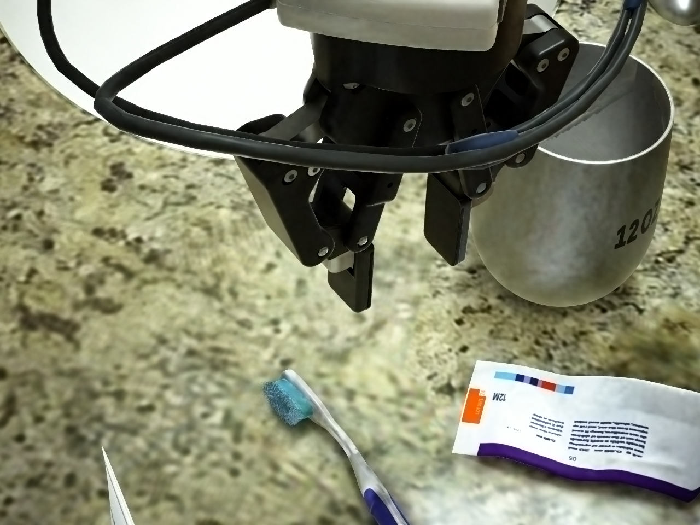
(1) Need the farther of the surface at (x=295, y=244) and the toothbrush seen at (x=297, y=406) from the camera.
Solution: The toothbrush seen at (x=297, y=406)
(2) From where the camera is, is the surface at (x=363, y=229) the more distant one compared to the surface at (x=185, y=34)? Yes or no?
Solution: Yes
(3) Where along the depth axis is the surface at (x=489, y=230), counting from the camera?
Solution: 75.3cm
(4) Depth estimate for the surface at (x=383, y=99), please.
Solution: 57.0cm
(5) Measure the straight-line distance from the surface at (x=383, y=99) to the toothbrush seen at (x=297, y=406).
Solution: 20.2cm
